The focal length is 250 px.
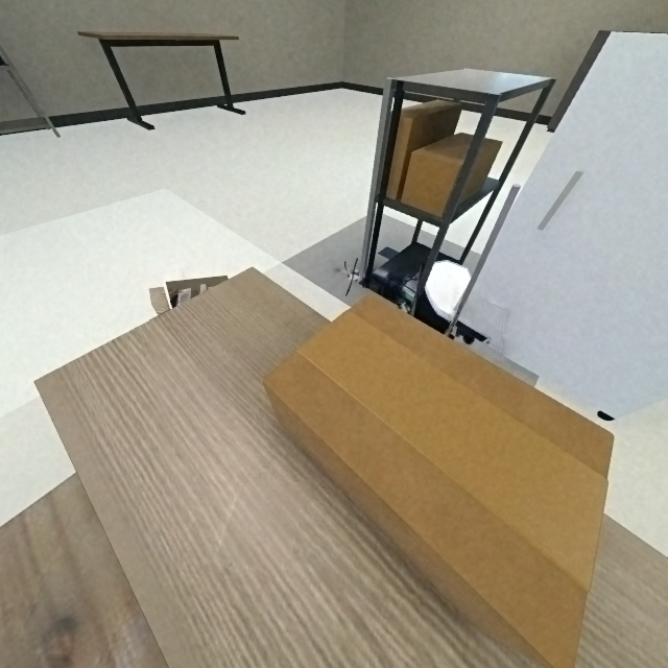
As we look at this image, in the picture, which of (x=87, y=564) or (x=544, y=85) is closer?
(x=87, y=564)

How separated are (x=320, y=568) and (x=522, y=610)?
9.3 centimetres

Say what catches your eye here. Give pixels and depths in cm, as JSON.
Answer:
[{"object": "cardboard box", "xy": [521, 455], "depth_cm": 11.2}]

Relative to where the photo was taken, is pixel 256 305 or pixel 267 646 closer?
pixel 267 646

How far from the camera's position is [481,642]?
12.0 centimetres

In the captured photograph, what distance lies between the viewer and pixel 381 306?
0.170 metres

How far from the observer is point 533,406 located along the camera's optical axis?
127 mm

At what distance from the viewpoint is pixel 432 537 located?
0.306ft

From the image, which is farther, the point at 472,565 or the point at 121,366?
the point at 121,366

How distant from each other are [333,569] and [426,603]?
49 mm

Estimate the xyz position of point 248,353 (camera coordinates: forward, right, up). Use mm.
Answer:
(220, -75, -17)

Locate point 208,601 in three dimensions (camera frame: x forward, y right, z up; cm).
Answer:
(12.6, -6.3, -13.4)

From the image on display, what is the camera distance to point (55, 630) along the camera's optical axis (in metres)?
0.202

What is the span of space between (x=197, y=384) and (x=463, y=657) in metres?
0.219

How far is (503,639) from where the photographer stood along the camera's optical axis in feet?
0.312

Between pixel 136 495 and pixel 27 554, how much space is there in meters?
0.207

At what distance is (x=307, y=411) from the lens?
12.2 cm

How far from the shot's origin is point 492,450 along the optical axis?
113 millimetres
